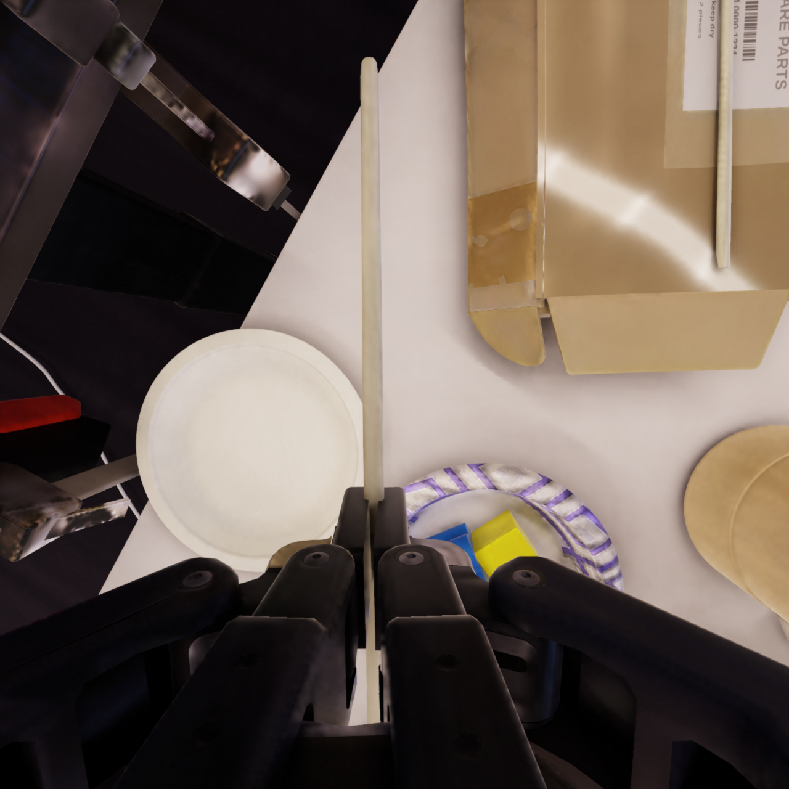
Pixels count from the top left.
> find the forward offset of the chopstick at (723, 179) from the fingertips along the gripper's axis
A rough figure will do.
I'd say 4in.
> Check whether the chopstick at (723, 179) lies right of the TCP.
Yes.
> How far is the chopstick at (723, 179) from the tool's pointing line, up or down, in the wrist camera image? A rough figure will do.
Shift 5in up to line up.
